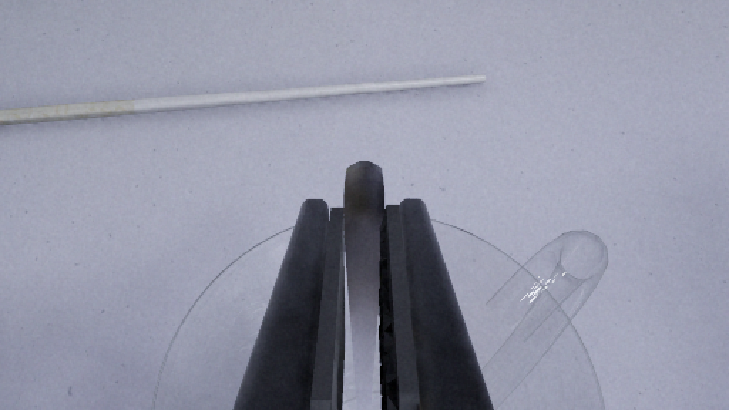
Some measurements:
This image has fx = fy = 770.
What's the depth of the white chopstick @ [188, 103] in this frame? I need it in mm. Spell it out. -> three hundred twenty-four millimetres
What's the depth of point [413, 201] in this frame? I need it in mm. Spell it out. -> one hundred eighteen millimetres
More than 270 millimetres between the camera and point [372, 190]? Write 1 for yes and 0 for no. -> 0
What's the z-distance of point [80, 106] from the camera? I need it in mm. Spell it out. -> three hundred twenty-four millimetres
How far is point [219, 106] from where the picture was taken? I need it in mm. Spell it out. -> three hundred twenty-seven millimetres
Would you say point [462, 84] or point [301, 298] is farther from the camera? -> point [462, 84]
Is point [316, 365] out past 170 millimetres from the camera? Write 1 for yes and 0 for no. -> 0
